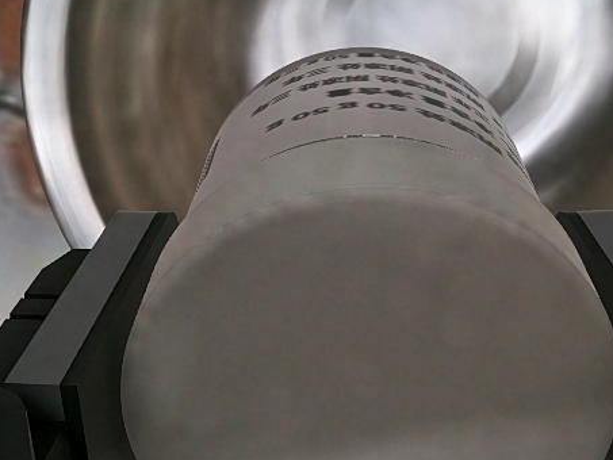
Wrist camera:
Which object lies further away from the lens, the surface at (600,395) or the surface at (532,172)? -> The surface at (532,172).
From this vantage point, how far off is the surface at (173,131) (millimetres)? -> 167 millimeters.
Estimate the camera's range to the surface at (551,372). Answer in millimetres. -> 88 millimeters.
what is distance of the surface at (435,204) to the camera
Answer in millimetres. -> 80 millimeters.
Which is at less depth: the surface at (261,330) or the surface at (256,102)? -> The surface at (261,330).
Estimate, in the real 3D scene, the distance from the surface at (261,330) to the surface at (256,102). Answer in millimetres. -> 41 millimeters.
